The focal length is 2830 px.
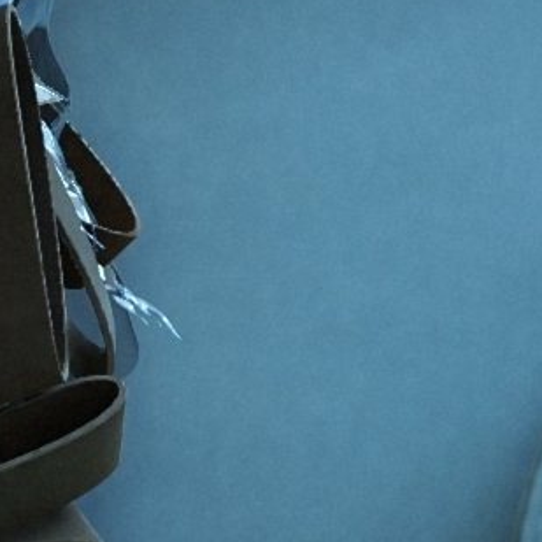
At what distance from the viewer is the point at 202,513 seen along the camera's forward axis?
15.30 inches

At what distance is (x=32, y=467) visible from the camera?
14.29 inches

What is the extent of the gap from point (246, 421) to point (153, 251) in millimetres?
44

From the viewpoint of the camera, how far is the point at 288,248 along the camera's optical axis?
1.436ft

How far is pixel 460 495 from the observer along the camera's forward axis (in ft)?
1.279

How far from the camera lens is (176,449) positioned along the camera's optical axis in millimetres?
400

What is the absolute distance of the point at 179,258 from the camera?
43.6cm

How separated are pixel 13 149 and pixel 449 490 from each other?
77 millimetres

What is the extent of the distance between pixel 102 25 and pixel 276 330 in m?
0.093

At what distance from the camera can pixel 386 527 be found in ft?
1.263

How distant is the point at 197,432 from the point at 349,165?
70 millimetres

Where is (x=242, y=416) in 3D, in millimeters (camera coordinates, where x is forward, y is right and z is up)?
(405, -4, -21)

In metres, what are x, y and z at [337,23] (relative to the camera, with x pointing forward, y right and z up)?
(0.490, 0.012, 0.043)

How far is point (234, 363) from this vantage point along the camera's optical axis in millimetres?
415

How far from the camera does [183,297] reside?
0.428 meters

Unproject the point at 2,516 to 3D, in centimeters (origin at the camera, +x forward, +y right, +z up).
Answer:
(36.6, -3.5, -3.2)
